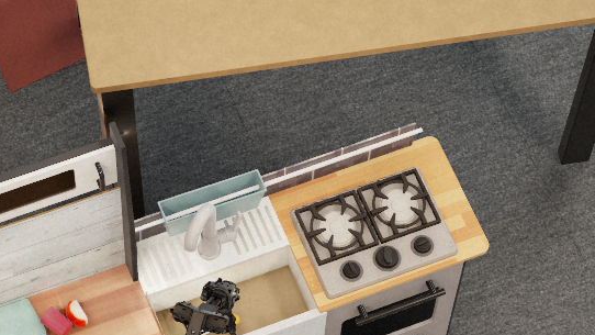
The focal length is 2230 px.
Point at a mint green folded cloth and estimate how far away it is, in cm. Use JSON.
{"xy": [12, 330], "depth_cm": 447.1}
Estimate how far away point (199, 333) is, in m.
4.124
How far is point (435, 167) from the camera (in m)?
4.659
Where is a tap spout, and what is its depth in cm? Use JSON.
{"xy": [206, 214], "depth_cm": 435.7}
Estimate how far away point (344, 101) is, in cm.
532.9
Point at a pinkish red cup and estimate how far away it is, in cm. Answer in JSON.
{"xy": [60, 327], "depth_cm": 444.5}
